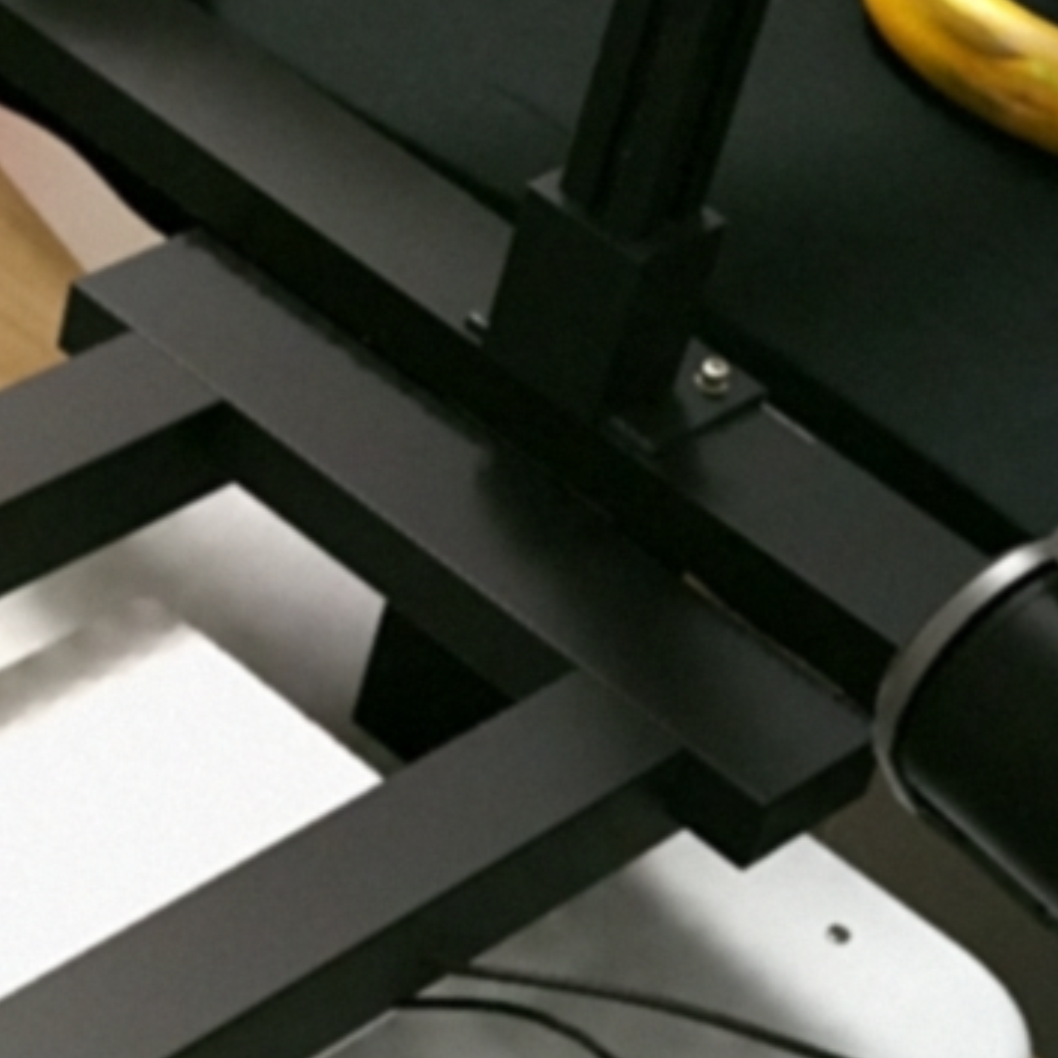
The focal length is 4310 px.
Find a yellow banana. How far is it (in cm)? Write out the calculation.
Location: (1014, 85)
Edge pixels: (971, 110), (1042, 21)
Apparent size = √((1042 − 971)² + (110 − 21)²) = 114 px
Real size ≈ 3.8 cm
Depth = focal length × real size / apparent size = 4310 × 3.8 / 114 = 143.7 cm
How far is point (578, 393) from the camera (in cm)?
122.4
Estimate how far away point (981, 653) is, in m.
0.880
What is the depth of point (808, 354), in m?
1.356
